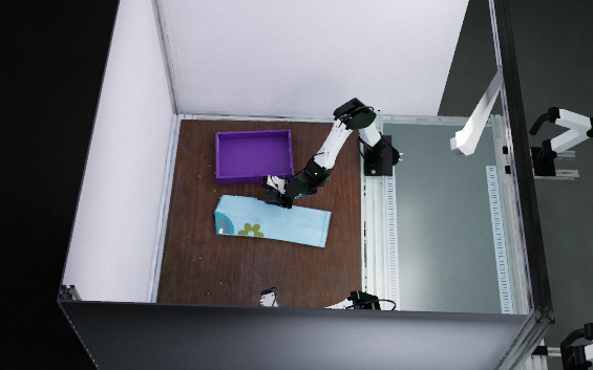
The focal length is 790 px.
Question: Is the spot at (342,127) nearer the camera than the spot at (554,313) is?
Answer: yep

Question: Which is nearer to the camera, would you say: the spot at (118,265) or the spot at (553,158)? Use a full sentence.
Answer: Between the spot at (118,265) and the spot at (553,158), the one closer to the camera is the spot at (118,265).

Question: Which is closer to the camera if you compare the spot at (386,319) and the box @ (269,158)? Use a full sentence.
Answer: Between the spot at (386,319) and the box @ (269,158), the one that comes first in depth is the spot at (386,319).

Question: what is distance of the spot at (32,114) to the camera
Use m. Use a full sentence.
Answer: Along the camera's viewing axis, the spot at (32,114) is 4.07 m out.

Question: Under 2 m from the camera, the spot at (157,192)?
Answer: nope

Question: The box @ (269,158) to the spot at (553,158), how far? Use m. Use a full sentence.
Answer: In the real scene, the box @ (269,158) and the spot at (553,158) are separated by 1.07 m, point to point.

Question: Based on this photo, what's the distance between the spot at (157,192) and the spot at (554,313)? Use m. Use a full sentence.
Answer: The Euclidean distance from the spot at (157,192) to the spot at (554,313) measures 1.86 m.

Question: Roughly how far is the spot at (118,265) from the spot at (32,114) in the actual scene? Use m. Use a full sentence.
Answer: The Euclidean distance from the spot at (118,265) to the spot at (32,114) measures 2.05 m.

